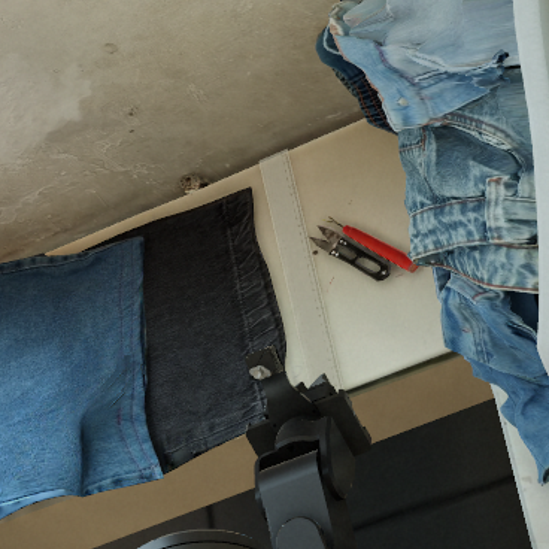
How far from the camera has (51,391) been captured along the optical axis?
211.9 cm

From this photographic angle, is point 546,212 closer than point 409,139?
Yes

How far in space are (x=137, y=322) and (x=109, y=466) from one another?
0.529ft

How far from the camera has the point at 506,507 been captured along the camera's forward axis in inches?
105.83

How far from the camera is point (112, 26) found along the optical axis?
196.1 centimetres

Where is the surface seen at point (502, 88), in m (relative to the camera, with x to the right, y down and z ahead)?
(0.196, -0.160, 1.767)

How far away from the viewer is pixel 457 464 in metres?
2.744

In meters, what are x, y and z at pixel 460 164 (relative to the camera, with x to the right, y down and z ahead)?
(0.165, -0.097, 1.820)

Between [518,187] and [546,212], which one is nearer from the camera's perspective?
[546,212]

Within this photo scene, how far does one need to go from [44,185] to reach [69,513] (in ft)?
2.587

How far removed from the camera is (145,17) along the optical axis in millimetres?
1959

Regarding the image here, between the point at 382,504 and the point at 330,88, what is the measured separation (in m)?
0.832

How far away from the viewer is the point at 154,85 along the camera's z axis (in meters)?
2.051

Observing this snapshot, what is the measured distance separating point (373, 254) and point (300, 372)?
13.9cm

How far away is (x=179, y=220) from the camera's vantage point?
2.168 meters

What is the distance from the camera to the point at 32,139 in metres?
2.089

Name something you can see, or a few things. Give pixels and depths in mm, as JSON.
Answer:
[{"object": "clear plastic ruler", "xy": [309, 299], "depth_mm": 2058}, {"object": "black denim trousers", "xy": [199, 315], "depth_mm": 2104}, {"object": "small black thread snips", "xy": [331, 237], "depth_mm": 2077}]
